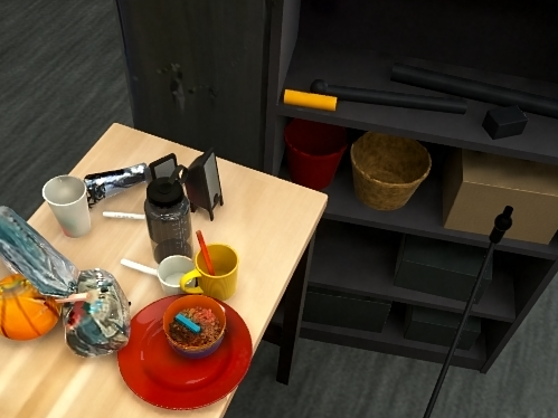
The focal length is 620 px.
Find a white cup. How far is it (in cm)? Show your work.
Pixel: (60, 190)
Opposite edges: (62, 175), (70, 238)
Size in the image = sqrt((70 - 62)^2 + (238 - 175)^2) = 64 px
Real size: about 14.0 cm
Depth = focal length * real size / size in the image = 620 * 14.0 / 64 = 135.6 cm
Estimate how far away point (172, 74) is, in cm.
153.3
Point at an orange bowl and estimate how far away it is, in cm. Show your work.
Pixel: (216, 309)
Opposite edges: (163, 321), (225, 321)
Size in the image = 225 - 163 = 62 px
Real size: about 12.2 cm
Depth = focal length * real size / size in the image = 620 * 12.2 / 62 = 122.0 cm
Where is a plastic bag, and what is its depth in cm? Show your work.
Pixel: (98, 307)
Opposite edges: (7, 206), (120, 349)
Size in the image = sqrt((120 - 7)^2 + (349 - 206)^2) = 182 px
Real size: about 34.6 cm
Depth = focal length * real size / size in the image = 620 * 34.6 / 182 = 117.9 cm
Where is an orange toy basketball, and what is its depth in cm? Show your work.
Pixel: (30, 307)
Opposite edges: (4, 336), (35, 287)
Size in the image = sqrt((35 - 4)^2 + (336 - 287)^2) = 58 px
Real size: about 11.0 cm
Depth = focal length * real size / size in the image = 620 * 11.0 / 58 = 117.6 cm
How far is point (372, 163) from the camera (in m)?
1.937
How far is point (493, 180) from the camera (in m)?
1.697
